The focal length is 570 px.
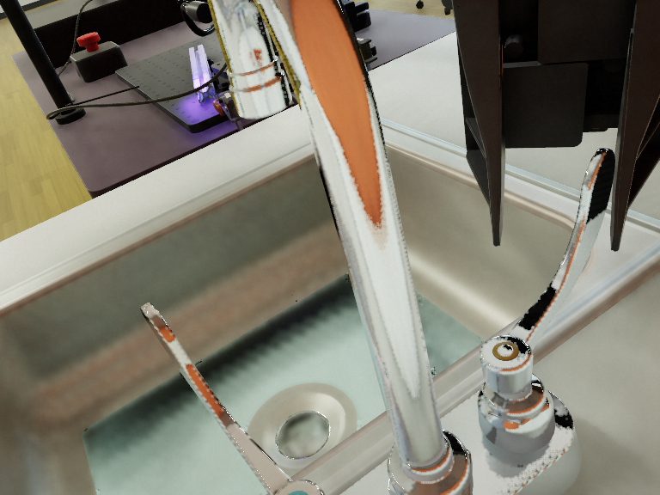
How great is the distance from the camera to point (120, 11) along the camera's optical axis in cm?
130.6

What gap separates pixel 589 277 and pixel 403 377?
213 mm

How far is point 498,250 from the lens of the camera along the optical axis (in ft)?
1.553

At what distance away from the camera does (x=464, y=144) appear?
516mm

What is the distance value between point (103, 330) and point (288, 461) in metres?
0.219

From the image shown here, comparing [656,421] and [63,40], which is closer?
[656,421]

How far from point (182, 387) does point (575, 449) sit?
0.367m

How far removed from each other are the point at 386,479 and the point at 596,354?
0.135 metres

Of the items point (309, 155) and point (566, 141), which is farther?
point (309, 155)

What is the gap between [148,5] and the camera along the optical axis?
1330 mm

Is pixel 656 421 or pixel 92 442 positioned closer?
pixel 656 421

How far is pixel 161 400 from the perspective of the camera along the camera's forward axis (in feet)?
1.675

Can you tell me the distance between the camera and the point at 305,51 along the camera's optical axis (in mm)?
122

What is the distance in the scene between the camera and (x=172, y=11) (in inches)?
53.64

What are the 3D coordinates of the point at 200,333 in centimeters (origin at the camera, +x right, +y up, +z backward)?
(-12.8, -8.4, -56.0)

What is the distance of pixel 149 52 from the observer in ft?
3.919

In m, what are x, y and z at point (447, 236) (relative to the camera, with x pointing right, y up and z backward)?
(0.110, 0.010, -0.533)

